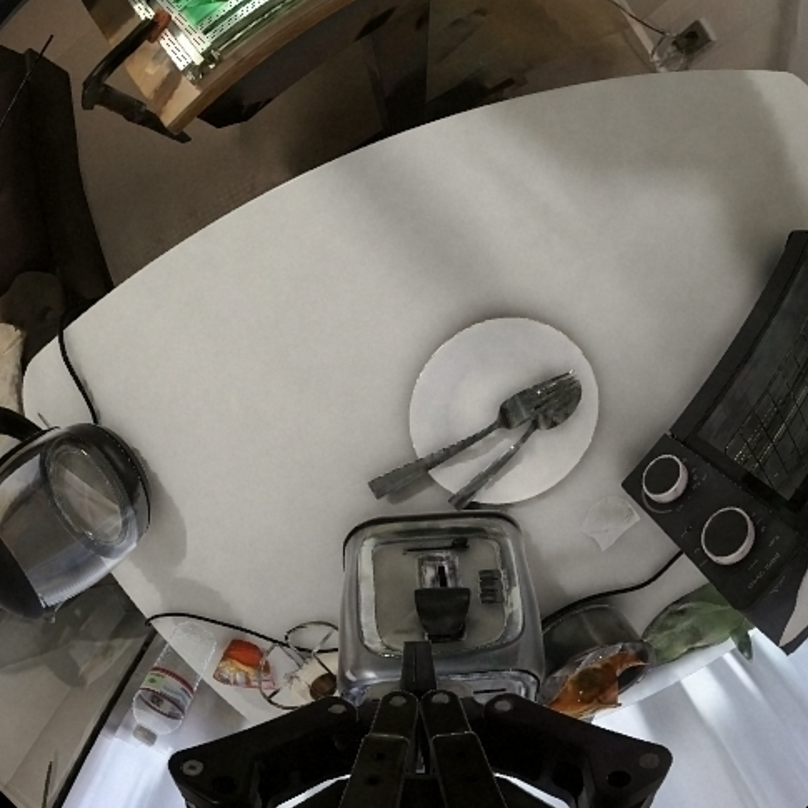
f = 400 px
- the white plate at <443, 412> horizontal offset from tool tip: right: 2.6 centimetres
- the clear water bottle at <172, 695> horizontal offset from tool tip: left: 28.3 centimetres
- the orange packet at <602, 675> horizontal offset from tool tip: right: 19.1 centimetres
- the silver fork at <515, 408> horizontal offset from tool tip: right: 8.9 centimetres
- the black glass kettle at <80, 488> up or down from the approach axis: up
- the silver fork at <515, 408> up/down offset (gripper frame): up: 11.1 centimetres
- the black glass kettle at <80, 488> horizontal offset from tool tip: left: 30.1 centimetres
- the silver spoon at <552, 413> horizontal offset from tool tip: right: 12.6 centimetres
